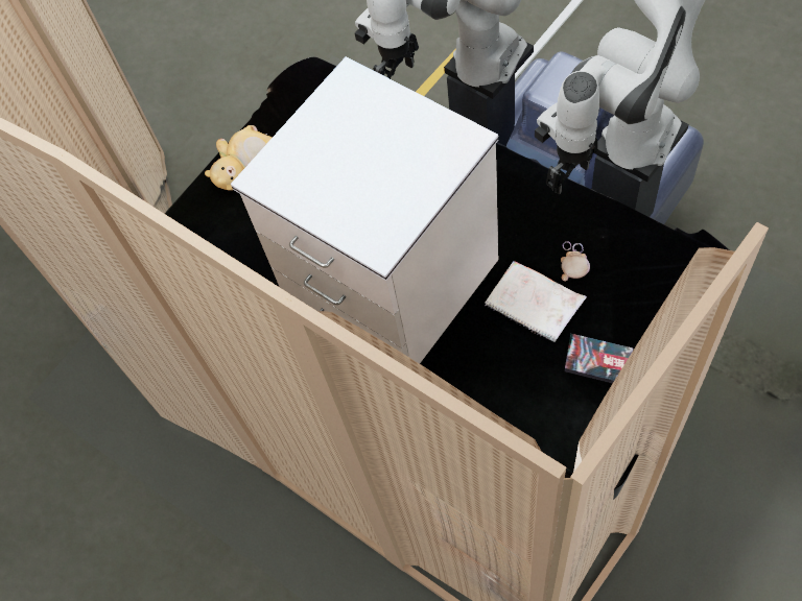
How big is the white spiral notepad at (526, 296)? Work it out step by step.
Real size ≈ 20.4 cm
Opposite edges: (499, 282), (569, 320)
Size in the image = √((569 − 499)² + (320 − 282)²) = 80 px
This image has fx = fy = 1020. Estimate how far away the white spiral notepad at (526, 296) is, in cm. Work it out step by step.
Distance from the camera = focal length × real size / size in the image = 1020 × 20.4 / 80 = 260.1 cm
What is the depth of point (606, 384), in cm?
245.5
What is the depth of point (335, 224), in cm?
205.0
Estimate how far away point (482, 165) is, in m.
2.15
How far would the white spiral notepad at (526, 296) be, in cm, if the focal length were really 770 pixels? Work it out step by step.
Distance from the camera = focal length × real size / size in the image = 770 × 20.4 / 80 = 196.3 cm
